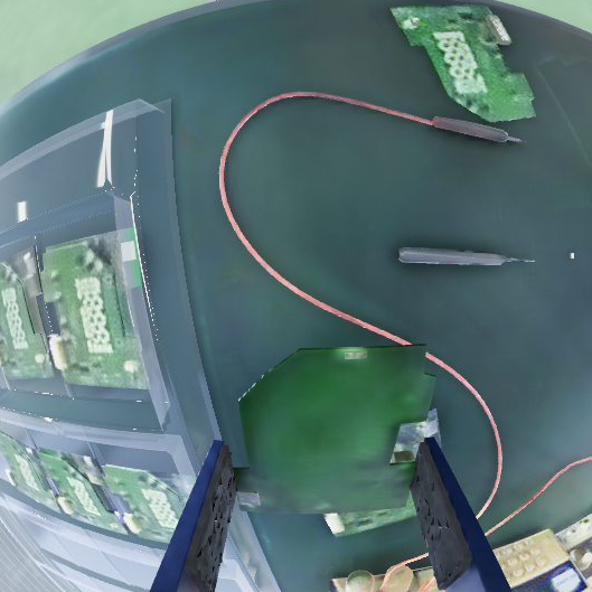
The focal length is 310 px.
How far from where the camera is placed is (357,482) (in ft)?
0.336

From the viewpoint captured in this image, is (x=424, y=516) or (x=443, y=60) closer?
(x=424, y=516)

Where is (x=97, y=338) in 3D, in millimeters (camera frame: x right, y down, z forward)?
(-109, 24, 148)

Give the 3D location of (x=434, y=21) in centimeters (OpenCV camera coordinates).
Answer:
(7.4, -15.1, 11.3)

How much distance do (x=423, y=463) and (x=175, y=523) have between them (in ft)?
0.609

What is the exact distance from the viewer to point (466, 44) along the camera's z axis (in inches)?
4.50

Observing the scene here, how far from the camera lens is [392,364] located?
86mm

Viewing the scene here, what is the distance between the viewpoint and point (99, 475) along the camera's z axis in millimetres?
170

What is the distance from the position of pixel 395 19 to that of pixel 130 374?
240mm

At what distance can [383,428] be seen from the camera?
9.3 centimetres

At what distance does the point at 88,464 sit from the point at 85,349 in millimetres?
98

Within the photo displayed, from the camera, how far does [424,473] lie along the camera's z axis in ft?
0.295

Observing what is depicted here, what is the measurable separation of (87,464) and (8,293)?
0.430ft

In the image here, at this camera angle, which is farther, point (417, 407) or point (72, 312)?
point (72, 312)

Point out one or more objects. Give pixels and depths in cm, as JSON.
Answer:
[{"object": "green circuit board", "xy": [336, 443], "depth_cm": 9.6}]

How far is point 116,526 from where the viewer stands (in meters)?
0.182

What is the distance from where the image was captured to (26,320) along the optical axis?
15.1 centimetres

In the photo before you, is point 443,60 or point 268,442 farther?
point 443,60
